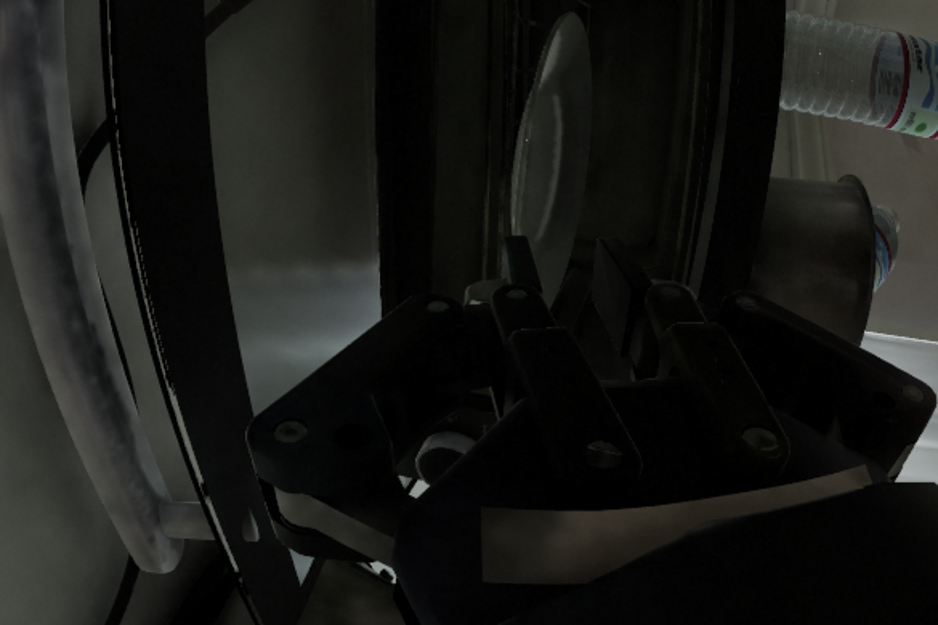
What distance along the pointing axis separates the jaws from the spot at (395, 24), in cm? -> 10.1cm
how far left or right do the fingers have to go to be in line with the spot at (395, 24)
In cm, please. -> Left 6.0cm
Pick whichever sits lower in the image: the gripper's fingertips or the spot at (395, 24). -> The gripper's fingertips
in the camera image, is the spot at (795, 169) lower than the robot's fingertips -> No
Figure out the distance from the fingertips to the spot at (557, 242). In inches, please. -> 7.0in
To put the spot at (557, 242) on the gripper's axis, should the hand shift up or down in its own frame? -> Down
